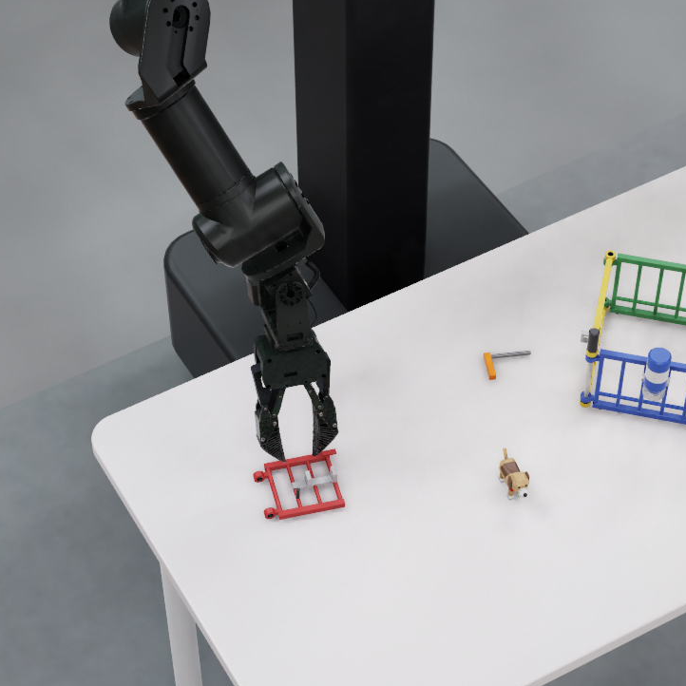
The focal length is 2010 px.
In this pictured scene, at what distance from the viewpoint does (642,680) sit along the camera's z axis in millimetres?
3260

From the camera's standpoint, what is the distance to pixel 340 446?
101.23 inches

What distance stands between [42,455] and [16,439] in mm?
61

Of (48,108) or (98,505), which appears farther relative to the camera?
(48,108)

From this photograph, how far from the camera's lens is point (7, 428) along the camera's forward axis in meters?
3.586

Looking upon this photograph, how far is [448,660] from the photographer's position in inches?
93.19

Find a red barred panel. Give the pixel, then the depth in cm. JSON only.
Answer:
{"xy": [257, 476], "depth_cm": 252.4}

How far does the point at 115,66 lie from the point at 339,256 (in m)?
1.125

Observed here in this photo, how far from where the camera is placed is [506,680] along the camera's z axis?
2350mm

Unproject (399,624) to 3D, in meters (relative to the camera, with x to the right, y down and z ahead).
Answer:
(0.067, 0.333, 2.399)

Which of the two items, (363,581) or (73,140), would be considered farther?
(73,140)

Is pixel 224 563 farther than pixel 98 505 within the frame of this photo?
No

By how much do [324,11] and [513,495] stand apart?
819 millimetres

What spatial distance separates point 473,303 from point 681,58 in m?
1.656

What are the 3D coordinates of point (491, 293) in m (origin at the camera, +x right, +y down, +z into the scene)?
(0.201, -0.068, 2.738)

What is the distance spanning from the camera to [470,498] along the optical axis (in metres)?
2.518

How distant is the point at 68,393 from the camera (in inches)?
143.14

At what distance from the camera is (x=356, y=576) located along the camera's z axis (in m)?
2.443
